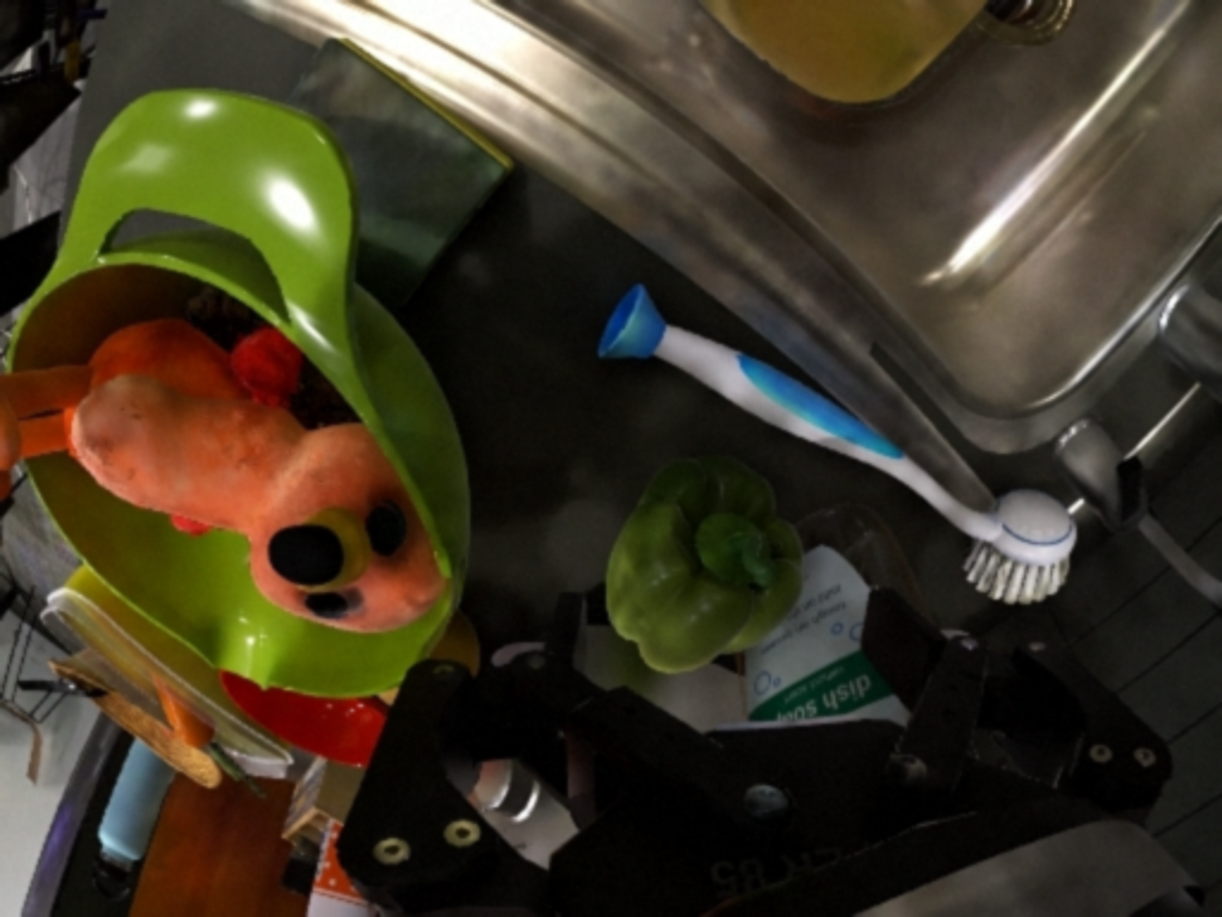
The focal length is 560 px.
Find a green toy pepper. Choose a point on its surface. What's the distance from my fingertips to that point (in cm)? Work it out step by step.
Where the fingertips would meet: pixel (723, 608), depth ≈ 16.8 cm
Green toy pepper: pixel (679, 562), depth ≈ 18.5 cm
Ahead = object depth - fingertip depth = 18.5 - 16.8 = 1.7 cm
Right of the fingertips ≈ -1.2 cm
Down from the fingertips ≈ -1.2 cm
Distance = sqrt(ahead^2 + right^2 + down^2) = sqrt(1.7^2 + (-1.2)^2 + (-1.2)^2) = 2.4 cm
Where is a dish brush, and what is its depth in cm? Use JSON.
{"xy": [1015, 538], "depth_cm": 21.4}
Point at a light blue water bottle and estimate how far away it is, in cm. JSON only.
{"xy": [142, 779], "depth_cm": 47.6}
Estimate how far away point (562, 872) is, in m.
0.06
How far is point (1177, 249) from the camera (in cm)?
16.1
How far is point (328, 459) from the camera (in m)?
0.16
